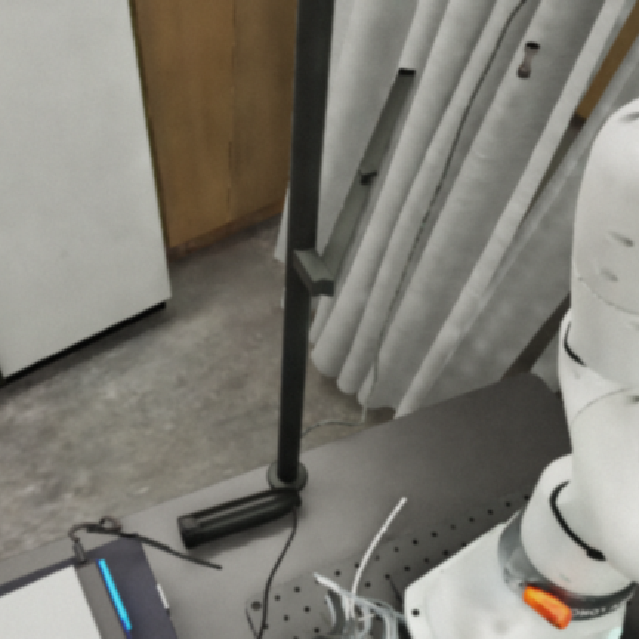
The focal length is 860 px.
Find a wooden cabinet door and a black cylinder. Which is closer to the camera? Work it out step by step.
Wooden cabinet door: pixel (201, 39), depth ≈ 194.5 cm
Black cylinder: pixel (258, 508), depth ≈ 102.2 cm
Depths: 102.2 < 194.5
Closer to the camera: black cylinder
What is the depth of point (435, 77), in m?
1.282
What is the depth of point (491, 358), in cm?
172.8
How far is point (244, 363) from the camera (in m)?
2.220
